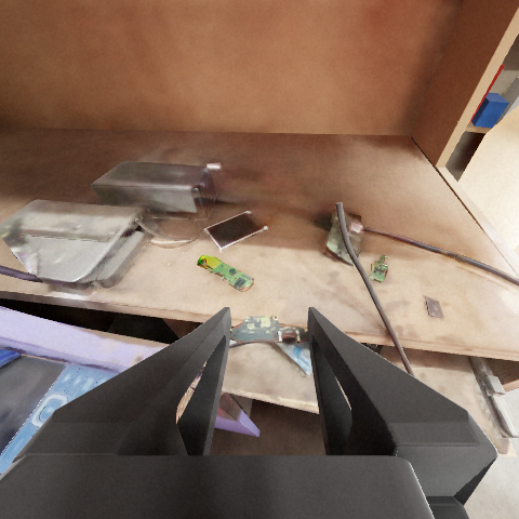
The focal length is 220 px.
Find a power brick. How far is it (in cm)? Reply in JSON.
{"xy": [172, 196], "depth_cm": 24.5}
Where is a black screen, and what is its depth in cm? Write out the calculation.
Position in the image: (241, 229)
Endpoints: (211, 240), (258, 219)
Apparent size = sqrt((258 - 211)**2 + (240 - 219)**2) = 51 px
Actual size ~ 5.9 cm
Depth = focal length * actual size / apparent size = 220 * 5.9 / 51 = 25.5 cm
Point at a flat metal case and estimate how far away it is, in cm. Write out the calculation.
Position in the image: (40, 244)
Endpoints: (2, 239), (118, 250)
Apparent size = sqrt((118 - 2)**2 + (250 - 239)**2) = 117 px
Actual size ~ 11.4 cm
Depth = focal length * actual size / apparent size = 220 * 11.4 / 117 = 21.4 cm
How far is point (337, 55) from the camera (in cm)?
36.7
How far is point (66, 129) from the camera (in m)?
0.517
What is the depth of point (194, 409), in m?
0.088
